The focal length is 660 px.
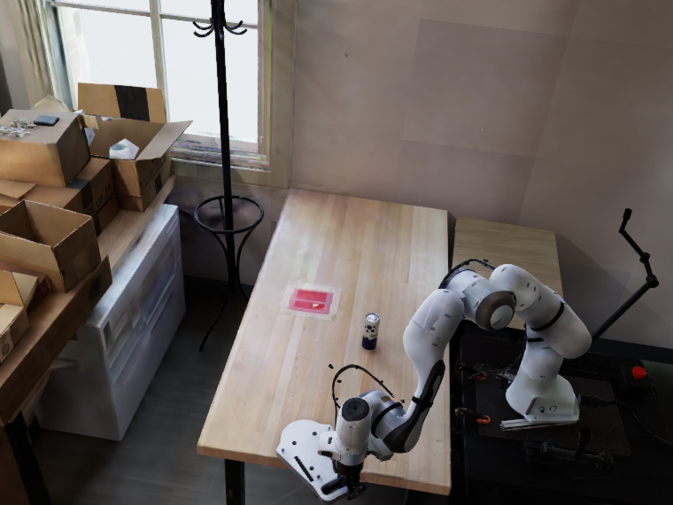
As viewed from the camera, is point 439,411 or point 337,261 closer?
point 439,411

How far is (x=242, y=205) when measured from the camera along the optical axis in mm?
3266

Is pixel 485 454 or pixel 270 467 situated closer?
pixel 485 454

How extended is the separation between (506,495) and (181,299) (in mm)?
1901

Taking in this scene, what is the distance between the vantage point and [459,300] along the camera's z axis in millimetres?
1651

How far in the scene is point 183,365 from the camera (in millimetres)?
3187

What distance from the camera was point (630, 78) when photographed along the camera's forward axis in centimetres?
264.0

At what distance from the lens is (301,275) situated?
2632mm

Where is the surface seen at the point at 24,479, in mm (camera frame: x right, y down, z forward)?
(-1073, 781, 2279)

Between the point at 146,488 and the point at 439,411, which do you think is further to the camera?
the point at 146,488

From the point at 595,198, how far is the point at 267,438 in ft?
6.111

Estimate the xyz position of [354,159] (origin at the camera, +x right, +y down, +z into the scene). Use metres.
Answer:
(0.083, -0.427, 3.028)

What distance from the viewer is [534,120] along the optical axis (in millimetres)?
2797

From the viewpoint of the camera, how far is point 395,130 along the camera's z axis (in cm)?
291.8

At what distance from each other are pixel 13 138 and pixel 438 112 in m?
1.690

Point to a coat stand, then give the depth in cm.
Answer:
(219, 19), 246.8 cm

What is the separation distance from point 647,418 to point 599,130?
4.062 ft

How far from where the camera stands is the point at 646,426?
6.891ft

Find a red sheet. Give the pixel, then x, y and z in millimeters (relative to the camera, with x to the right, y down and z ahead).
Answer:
(296, 299), at (-153, 176, 2508)
